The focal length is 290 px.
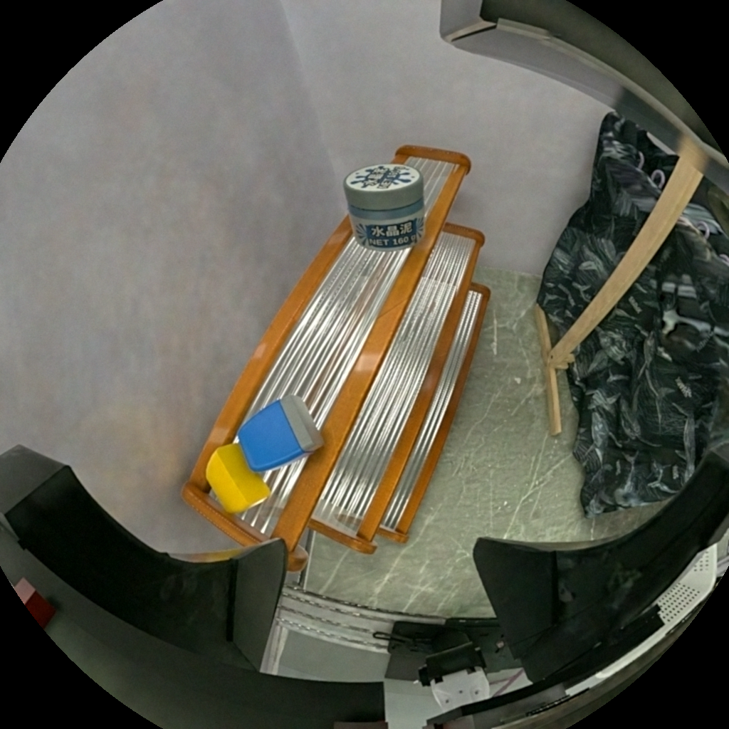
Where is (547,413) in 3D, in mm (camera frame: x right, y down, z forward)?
(332, 90, 444)

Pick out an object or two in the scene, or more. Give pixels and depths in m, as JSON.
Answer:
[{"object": "wooden clothes rack", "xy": [616, 284], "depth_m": 0.247}, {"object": "blue block", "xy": [283, 437], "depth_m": 0.174}, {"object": "yellow block", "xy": [230, 463], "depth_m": 0.171}]

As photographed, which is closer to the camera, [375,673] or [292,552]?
[292,552]

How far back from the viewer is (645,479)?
0.230 meters

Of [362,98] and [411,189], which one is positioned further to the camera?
[362,98]

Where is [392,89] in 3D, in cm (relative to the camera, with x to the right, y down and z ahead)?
(4.3, -42.4, 29.6)

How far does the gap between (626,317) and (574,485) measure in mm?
303

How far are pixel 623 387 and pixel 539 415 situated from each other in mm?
165

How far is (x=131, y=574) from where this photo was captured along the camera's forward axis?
2.6cm

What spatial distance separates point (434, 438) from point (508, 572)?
14.47 inches

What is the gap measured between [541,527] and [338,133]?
760 mm

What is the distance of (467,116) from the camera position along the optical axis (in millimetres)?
313

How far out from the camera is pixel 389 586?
367mm

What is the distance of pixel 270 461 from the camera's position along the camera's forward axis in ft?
0.558

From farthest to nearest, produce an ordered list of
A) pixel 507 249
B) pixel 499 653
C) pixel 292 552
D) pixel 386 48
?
pixel 507 249 → pixel 499 653 → pixel 386 48 → pixel 292 552

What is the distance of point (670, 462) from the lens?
18.9 centimetres

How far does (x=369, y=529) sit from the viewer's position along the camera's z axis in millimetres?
277

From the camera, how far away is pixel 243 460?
180mm
